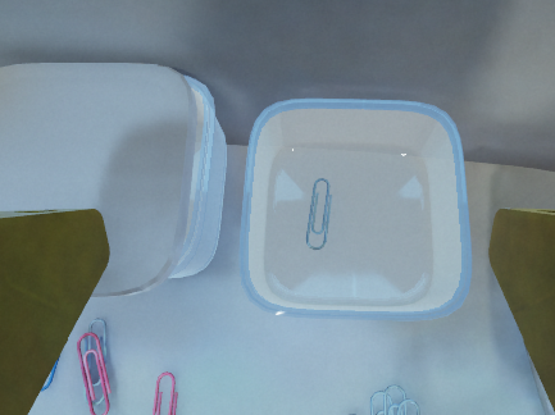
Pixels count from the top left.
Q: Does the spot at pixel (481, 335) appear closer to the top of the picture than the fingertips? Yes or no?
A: no
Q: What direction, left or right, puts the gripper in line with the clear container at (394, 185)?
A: right
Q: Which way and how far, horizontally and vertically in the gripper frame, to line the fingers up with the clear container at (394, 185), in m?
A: 0.038 m to the right; 0.018 m down
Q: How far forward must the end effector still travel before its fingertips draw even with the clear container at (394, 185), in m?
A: 0.074 m
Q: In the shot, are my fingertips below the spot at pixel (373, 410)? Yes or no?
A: no
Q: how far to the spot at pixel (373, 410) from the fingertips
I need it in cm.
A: 9.3 cm
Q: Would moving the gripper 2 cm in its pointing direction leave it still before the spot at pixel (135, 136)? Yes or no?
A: yes
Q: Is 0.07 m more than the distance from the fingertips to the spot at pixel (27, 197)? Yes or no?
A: no
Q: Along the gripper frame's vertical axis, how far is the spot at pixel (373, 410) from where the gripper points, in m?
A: 0.087 m down
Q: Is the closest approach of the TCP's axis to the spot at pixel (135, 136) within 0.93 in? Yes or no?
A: no
